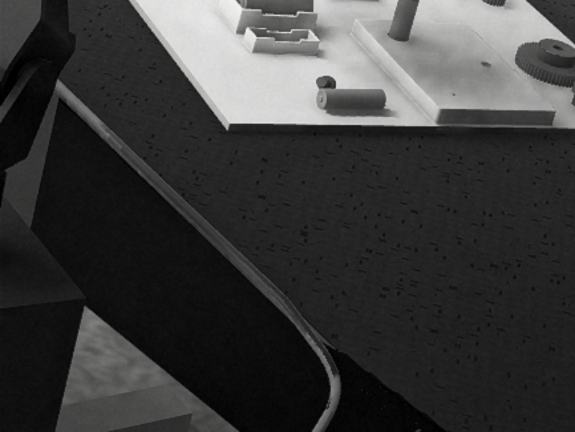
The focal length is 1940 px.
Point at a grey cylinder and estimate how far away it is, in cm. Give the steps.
Position in the image: (373, 103)
Opposite edges: (316, 99), (386, 99)
Size in the image = 386 - 316 = 70 px
Real size: about 5.3 cm
Distance = focal length * real size / size in the image = 1940 * 5.3 / 70 = 146.9 cm
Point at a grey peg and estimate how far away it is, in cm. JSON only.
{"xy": [403, 16], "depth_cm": 151.2}
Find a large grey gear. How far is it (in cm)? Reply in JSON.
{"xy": [529, 59], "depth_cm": 157.2}
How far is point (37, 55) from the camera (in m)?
1.068
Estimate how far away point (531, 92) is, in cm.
150.0
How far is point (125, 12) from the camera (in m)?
1.472
